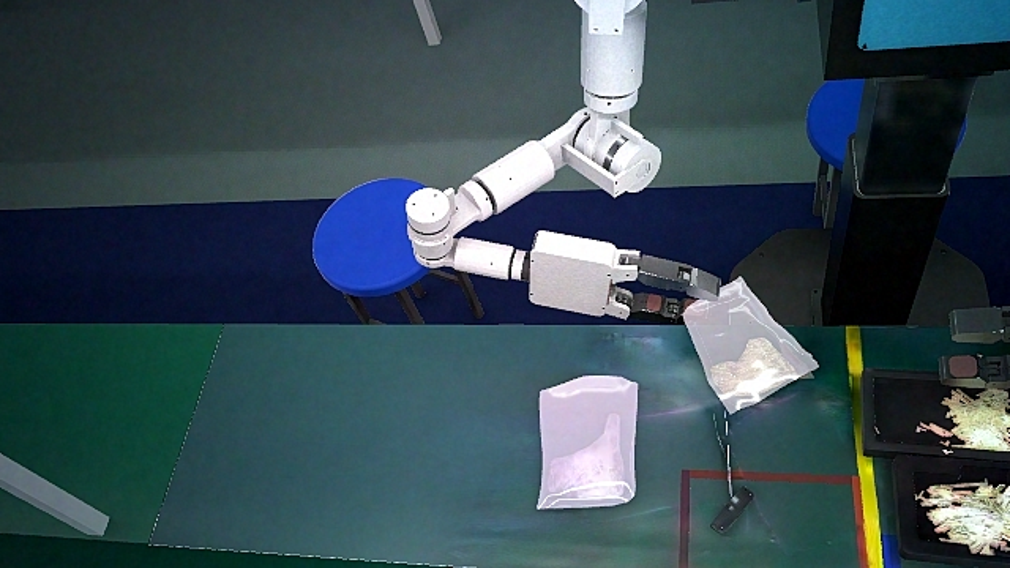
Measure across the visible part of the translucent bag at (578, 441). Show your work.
Physical size ≈ 13.5 cm
Edges: (541, 441), (634, 442)
Apparent size = √((634 − 541)² + (442 − 441)²) = 93 px
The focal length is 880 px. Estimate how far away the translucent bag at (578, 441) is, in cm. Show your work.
Depth = focal length × physical size / apparent size = 880 × 13.5 / 93 = 127.7 cm
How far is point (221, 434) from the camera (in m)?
1.425
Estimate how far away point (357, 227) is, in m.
2.002
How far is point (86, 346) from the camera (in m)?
1.590
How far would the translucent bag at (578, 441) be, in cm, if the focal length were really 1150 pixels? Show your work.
Depth = focal length × physical size / apparent size = 1150 × 13.5 / 93 = 166.9 cm
